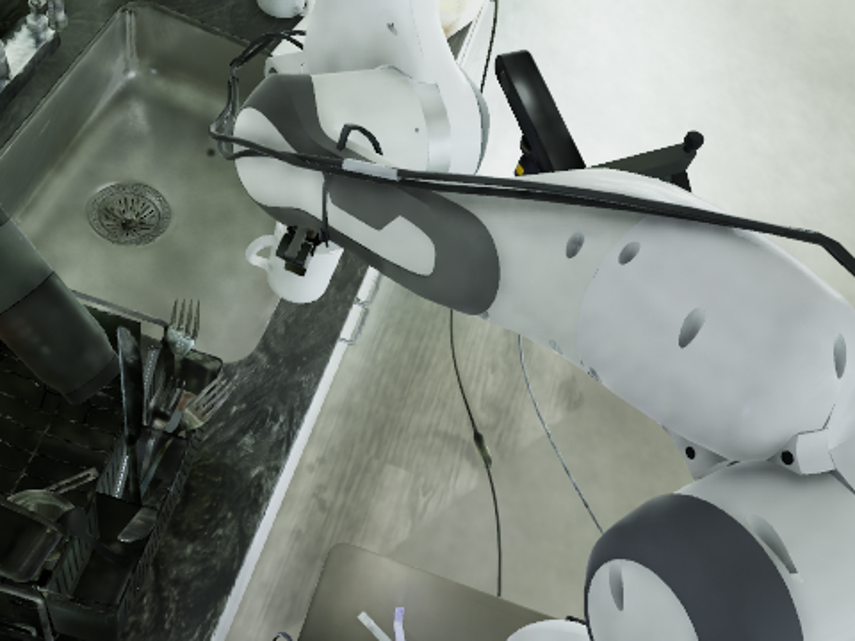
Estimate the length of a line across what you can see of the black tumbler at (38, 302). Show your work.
True size ≈ 7.3 cm
Endpoints: (0, 336), (64, 281)
Size in pixels = sqrt((64 - 0)^2 + (336 - 281)^2) = 84 px
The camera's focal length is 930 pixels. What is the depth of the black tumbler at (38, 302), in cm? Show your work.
Depth = focal length * true size / size in pixels = 930 * 7.3 / 84 = 80.8 cm
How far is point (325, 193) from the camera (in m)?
0.558
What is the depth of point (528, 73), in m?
0.892
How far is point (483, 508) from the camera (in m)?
2.037
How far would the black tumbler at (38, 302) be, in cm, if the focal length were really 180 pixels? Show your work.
Depth = focal length * true size / size in pixels = 180 * 7.3 / 84 = 15.6 cm
